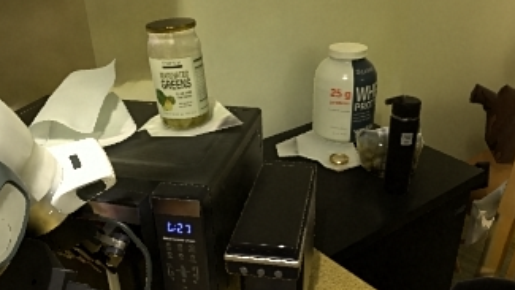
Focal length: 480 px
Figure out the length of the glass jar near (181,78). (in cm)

Somewhere around 18.7 cm.

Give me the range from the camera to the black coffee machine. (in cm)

The black coffee machine sits about 71.5 cm away.

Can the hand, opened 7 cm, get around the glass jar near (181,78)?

No

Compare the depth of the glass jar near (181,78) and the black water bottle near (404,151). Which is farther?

That would be the black water bottle.

